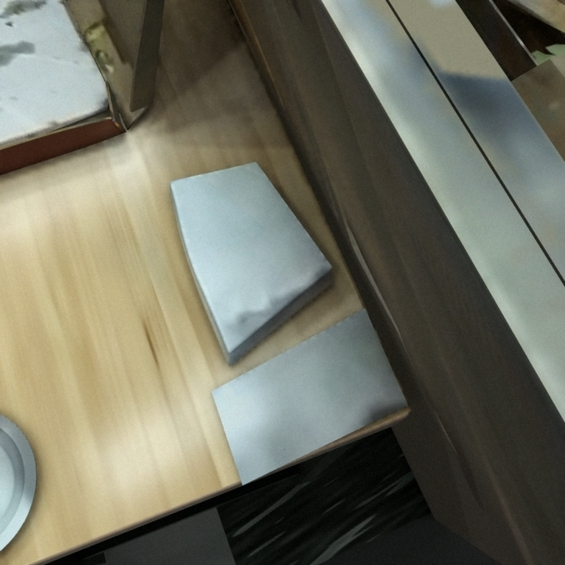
camera-to-cardboard pizza box @ (x=120, y=33) distance	31.5 in
lens-to-point (x=216, y=463) distance	24.9 in
estimated 3D distance, the flat grey rectangle @ (x=267, y=413) to the cardboard pizza box @ (x=120, y=33)	20.3 in
the flat grey rectangle @ (x=267, y=413) z-depth	25.6 in
depth margin point (x=190, y=195) over point (x=432, y=117)	14.1 in
depth of point (x=395, y=120)	13.8 in
